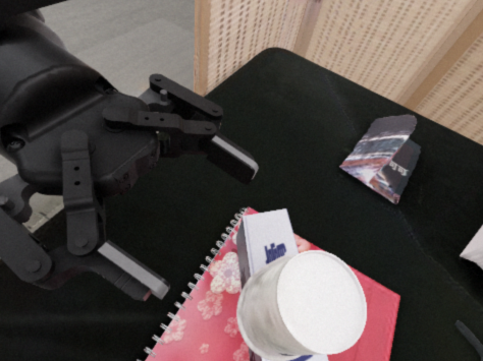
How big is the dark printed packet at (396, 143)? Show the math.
Physical size ≈ 12.3 cm
Edge pixels: (367, 186), (415, 117)
Apparent size = √((415 - 367)² + (186 - 117)²) = 84 px
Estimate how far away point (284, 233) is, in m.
0.24
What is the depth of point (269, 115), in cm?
43.2
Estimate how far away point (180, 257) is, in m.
0.28
